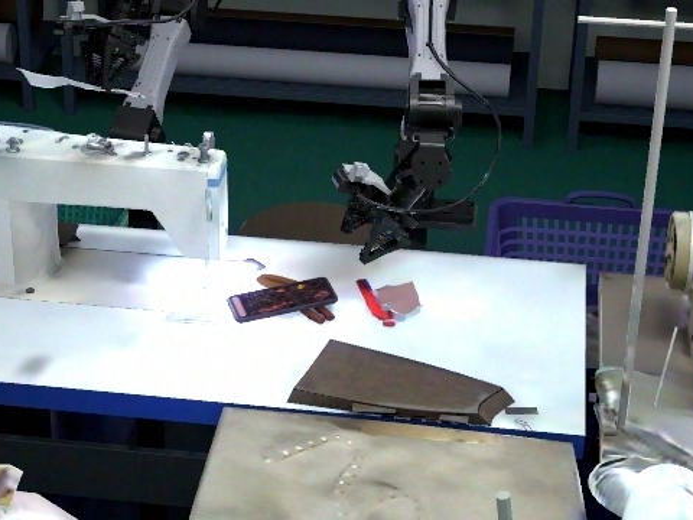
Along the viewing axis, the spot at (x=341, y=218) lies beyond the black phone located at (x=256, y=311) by 0.94 m.
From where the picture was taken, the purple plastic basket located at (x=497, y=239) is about 3.30 m away.
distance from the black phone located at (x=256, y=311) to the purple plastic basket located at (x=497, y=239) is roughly 0.82 m
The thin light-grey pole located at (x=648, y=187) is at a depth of 2.18 m.
